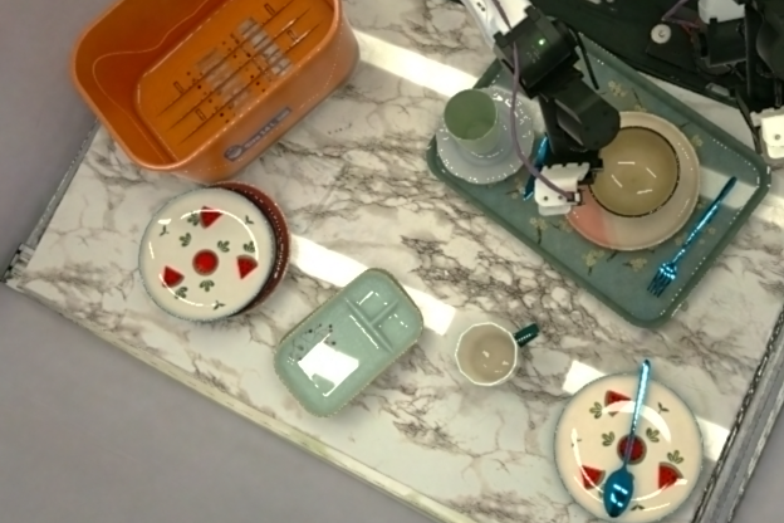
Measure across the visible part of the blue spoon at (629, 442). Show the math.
True size ≈ 21.7 cm
Opposite edges: (611, 517), (650, 363)
Size in the image = √((650 - 611)² + (517 - 363)²) = 159 px
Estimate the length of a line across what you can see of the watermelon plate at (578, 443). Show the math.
True size ≈ 20.6 cm
Opposite edges: (552, 450), (703, 450)
Size in the image = 703 - 552 = 151 px
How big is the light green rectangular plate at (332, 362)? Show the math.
True size ≈ 21.6 cm
Opposite edges: (291, 393), (403, 293)
Size in the image = √((403 - 291)² + (393 - 293)²) = 150 px
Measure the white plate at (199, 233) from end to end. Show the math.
True size ≈ 20.6 cm
Opposite edges: (156, 304), (254, 205)
Size in the image = √((254 - 156)² + (304 - 205)²) = 139 px
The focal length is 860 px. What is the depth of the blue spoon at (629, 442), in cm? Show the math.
Depth = focal length × true size / size in the image = 860 × 21.7 / 159 = 117.4 cm
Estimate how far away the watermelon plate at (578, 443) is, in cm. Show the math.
Depth = focal length × true size / size in the image = 860 × 20.6 / 151 = 117.3 cm
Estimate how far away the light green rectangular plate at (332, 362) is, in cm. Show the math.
Depth = focal length × true size / size in the image = 860 × 21.6 / 150 = 123.8 cm
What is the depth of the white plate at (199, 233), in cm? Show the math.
Depth = focal length × true size / size in the image = 860 × 20.6 / 139 = 127.5 cm
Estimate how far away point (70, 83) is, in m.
1.394
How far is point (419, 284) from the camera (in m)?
1.295
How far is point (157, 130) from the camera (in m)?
1.377
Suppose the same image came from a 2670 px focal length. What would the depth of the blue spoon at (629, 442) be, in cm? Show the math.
Depth = focal length × true size / size in the image = 2670 × 21.7 / 159 = 364.4 cm
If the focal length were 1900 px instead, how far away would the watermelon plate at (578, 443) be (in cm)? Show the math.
Depth = focal length × true size / size in the image = 1900 × 20.6 / 151 = 259.2 cm
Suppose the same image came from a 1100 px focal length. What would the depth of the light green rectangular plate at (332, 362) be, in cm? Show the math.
Depth = focal length × true size / size in the image = 1100 × 21.6 / 150 = 158.4 cm
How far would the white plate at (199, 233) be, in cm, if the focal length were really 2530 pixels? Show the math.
Depth = focal length × true size / size in the image = 2530 × 20.6 / 139 = 374.9 cm
